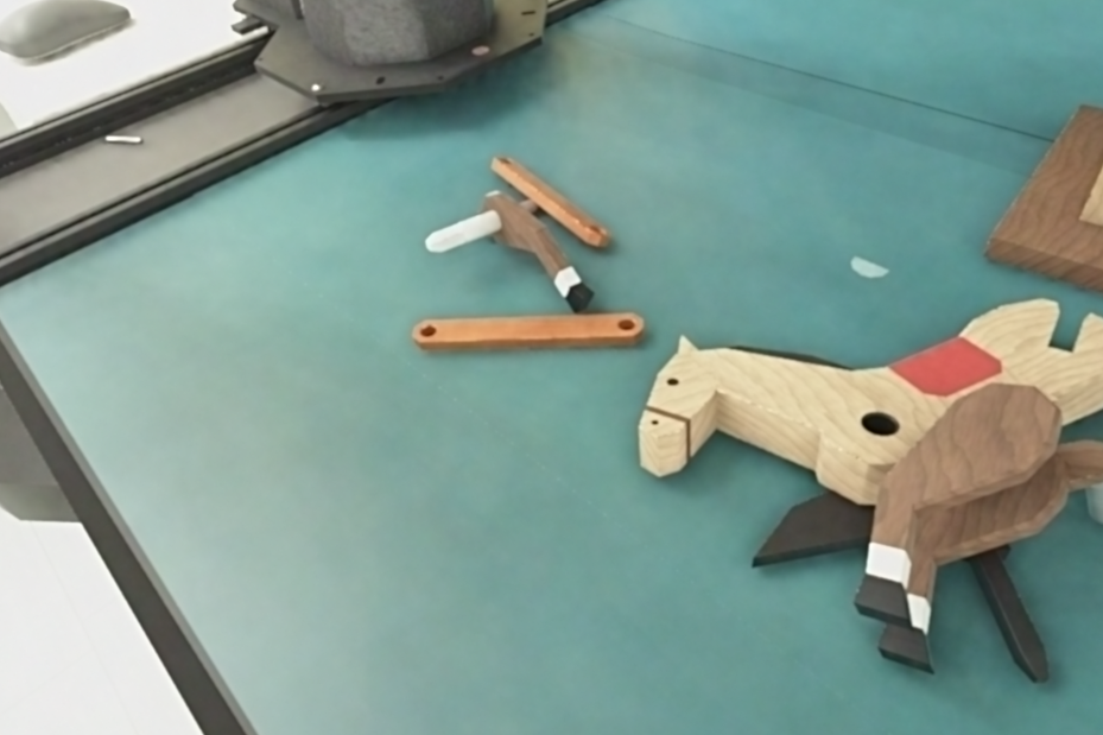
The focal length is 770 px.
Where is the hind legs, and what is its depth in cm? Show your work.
Pixel: (974, 493)
Edges: (858, 611), (1058, 438)
Size in pixels = sqrt((1058 - 858)^2 + (611 - 438)^2) = 264 px
Physical size: about 7.5 cm
Depth = focal length * physical size / size in pixels = 770 * 7.5 / 264 = 21.9 cm
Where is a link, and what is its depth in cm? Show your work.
Pixel: (533, 327)
Edges: (413, 336), (643, 328)
Size in pixels = sqrt((643 - 413)^2 + (336 - 328)^2) = 230 px
Physical size: about 10.4 cm
Depth = focal length * physical size / size in pixels = 770 * 10.4 / 230 = 34.8 cm
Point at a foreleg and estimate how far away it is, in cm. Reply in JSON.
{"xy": [533, 233], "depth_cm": 35.8}
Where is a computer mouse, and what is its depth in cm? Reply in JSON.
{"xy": [57, 16], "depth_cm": 67.8}
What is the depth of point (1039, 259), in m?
0.34
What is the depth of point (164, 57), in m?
0.66
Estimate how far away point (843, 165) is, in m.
0.42
